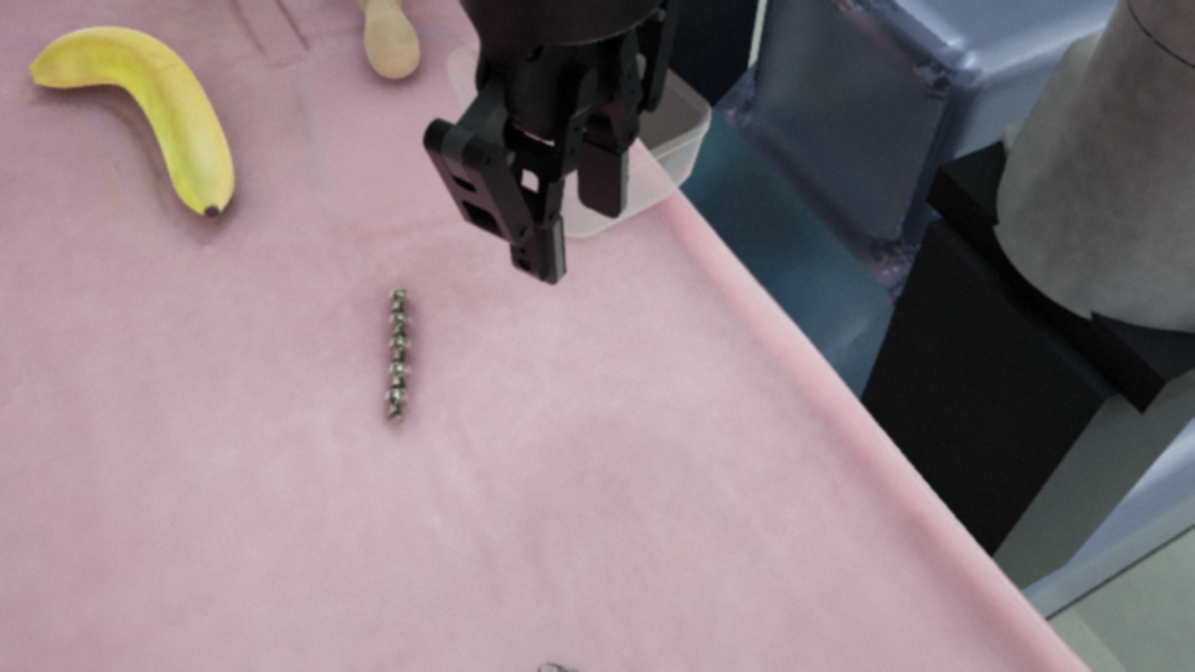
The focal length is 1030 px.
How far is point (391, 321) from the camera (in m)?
0.534
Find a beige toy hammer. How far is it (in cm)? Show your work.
Location: (399, 42)
Edge pixels: (364, 41), (415, 34)
Size in pixels = sqrt((415 - 364)**2 + (41 - 34)**2) = 51 px
Physical size ~ 3.3 cm
Depth = focal length * physical size / size in pixels = 1030 * 3.3 / 51 = 66.6 cm
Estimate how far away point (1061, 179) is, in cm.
51.4
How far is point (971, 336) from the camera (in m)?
0.604
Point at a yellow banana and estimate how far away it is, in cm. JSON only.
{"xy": [161, 77], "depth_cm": 60.9}
